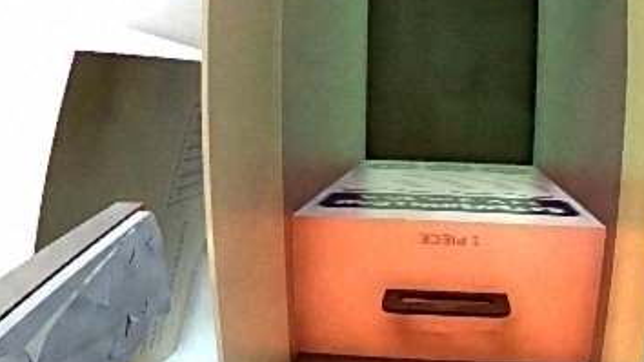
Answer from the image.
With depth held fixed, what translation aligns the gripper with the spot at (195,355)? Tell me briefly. Approximately 7.4 inches to the left and 8.6 inches down.
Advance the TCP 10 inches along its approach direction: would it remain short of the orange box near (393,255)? no
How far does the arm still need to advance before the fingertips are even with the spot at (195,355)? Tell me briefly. 10.9 inches or so.
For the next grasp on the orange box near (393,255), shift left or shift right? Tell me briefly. Left for the orange box near (393,255).
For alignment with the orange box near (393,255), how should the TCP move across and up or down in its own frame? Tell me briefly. Go 0.6 inches to the left and 2.0 inches down.
